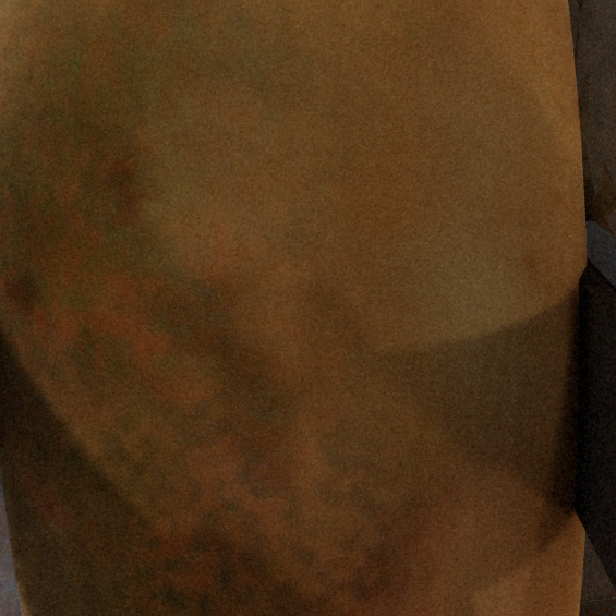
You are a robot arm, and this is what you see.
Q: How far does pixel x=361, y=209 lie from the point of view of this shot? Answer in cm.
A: The depth is 4.8 centimetres.
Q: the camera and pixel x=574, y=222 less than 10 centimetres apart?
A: yes
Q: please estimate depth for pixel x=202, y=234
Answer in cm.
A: Approximately 4.8 centimetres.
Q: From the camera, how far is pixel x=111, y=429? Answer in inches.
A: About 2.0 inches.
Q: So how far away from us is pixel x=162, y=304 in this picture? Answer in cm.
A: Its depth is about 4.9 centimetres.
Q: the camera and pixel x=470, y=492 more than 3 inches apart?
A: no
